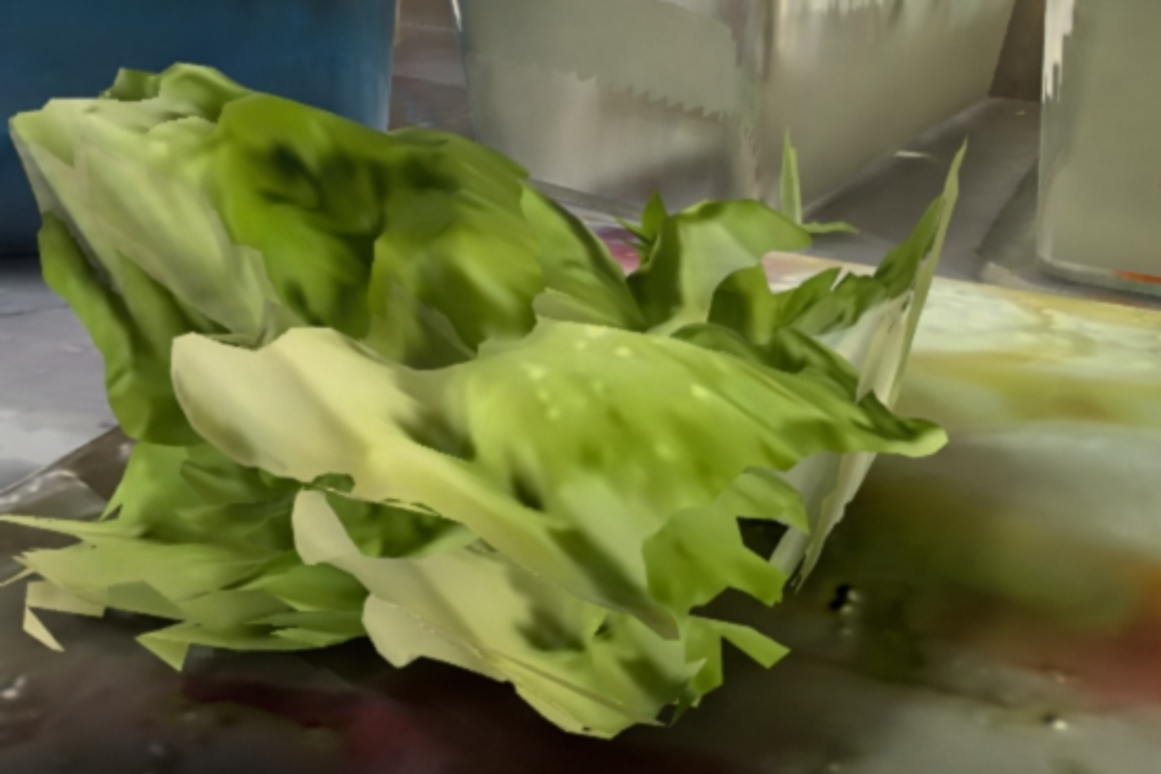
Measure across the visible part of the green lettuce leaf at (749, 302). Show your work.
Real span ≈ 6.5 cm
Endpoints: (645, 319), (934, 273)
Apparent span = sqrt((934 - 645)^2 + (319 - 273)^2) = 293 px
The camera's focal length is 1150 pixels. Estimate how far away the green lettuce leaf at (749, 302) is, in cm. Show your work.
Distance from the camera = focal length * real span / apparent span = 1150 * 6.5 / 293 = 25.5 cm
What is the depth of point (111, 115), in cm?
19.5
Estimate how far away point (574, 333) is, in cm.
17.8
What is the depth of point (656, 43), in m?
0.41
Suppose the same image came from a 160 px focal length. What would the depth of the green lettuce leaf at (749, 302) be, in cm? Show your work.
Distance from the camera = focal length * real span / apparent span = 160 * 6.5 / 293 = 3.5 cm
